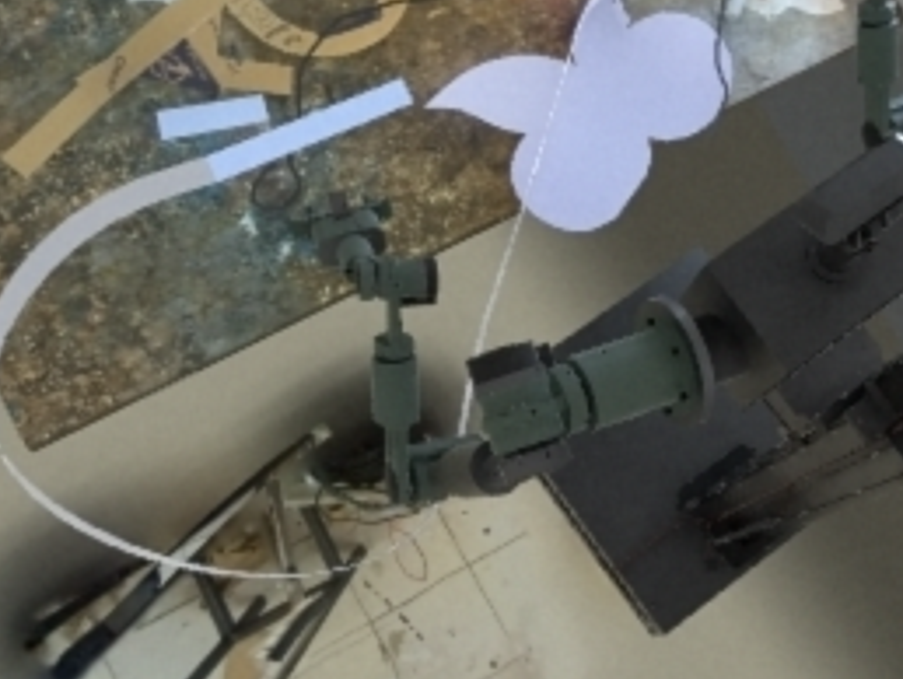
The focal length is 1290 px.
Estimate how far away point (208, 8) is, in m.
2.191
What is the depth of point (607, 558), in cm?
247.6
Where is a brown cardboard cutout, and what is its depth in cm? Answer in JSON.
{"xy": [197, 75], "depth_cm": 217.0}
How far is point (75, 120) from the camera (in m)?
2.122
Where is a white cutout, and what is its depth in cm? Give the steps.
Location: (575, 183)
Edge pixels: (471, 70), (615, 214)
Size in pixels = sqrt((615 - 471)**2 + (214 - 70)**2) = 204 px
True size ~ 35.4 cm
Distance = focal length * true size / size in pixels = 1290 * 35.4 / 204 = 223.9 cm
